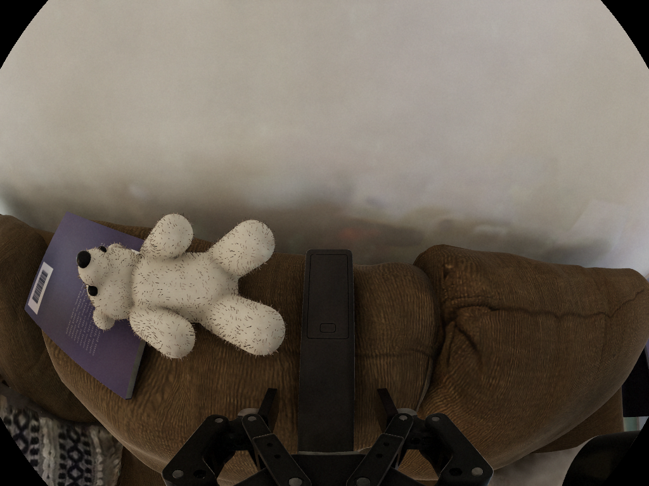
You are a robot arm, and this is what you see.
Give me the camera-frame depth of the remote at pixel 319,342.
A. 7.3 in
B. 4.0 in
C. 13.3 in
A.
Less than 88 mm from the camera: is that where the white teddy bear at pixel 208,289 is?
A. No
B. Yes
A.
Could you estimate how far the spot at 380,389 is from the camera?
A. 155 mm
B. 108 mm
A.
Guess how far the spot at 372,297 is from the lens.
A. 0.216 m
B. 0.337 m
A.
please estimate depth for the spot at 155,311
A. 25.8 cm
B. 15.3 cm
B.
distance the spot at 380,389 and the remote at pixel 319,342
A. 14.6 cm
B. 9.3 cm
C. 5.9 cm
C.
